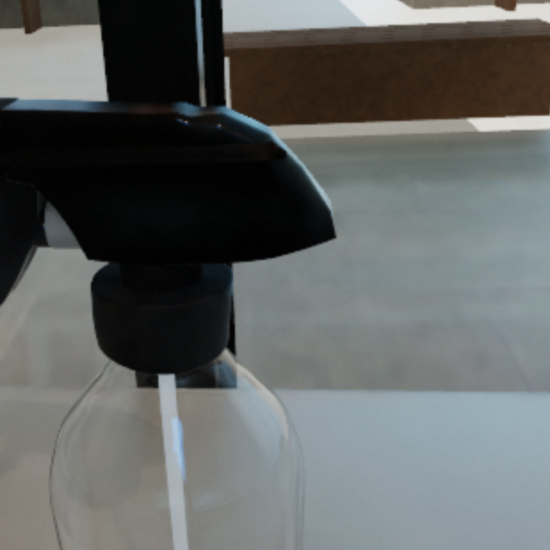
The distance from the camera to the point at (312, 549) is 298 millimetres.
The distance from the camera to the point at (153, 132) is 149 millimetres.
The distance from the camera to the point at (392, 474) is 336 millimetres.
The distance from the camera to the point at (38, 410) is 375 millimetres.
